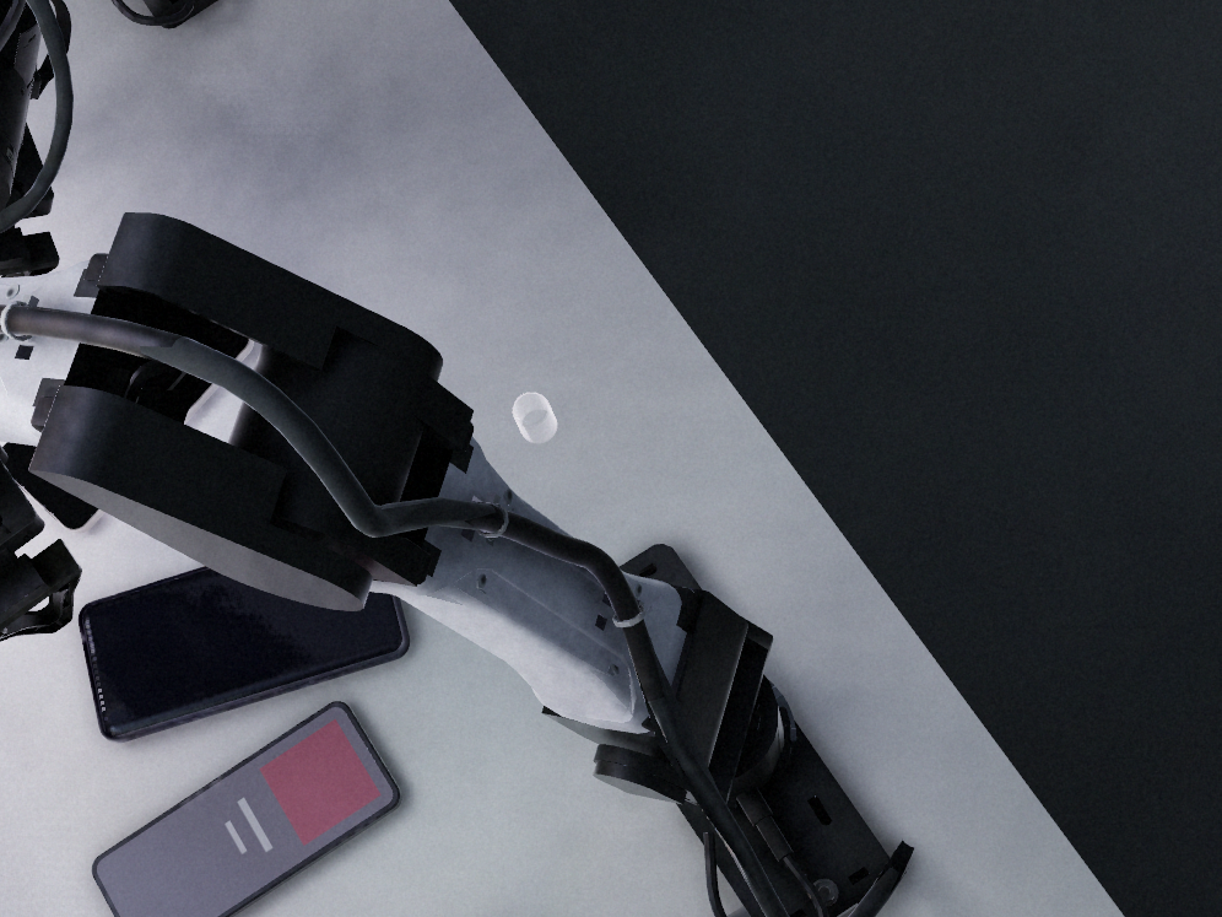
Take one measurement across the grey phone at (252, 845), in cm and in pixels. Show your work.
True span ≈ 6.5 cm
Endpoints: (210, 781), (278, 886)
Span in the image = √((278 - 210)² + (886 - 781)²) = 125 px
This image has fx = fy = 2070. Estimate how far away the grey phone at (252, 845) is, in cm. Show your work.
Depth = focal length × true span / span in the image = 2070 × 6.5 / 125 = 107.6 cm
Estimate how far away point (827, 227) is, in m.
1.99
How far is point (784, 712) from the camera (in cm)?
99.0
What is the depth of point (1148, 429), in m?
1.87
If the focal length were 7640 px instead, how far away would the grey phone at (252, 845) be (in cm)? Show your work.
Depth = focal length × true span / span in the image = 7640 × 6.5 / 125 = 397.3 cm
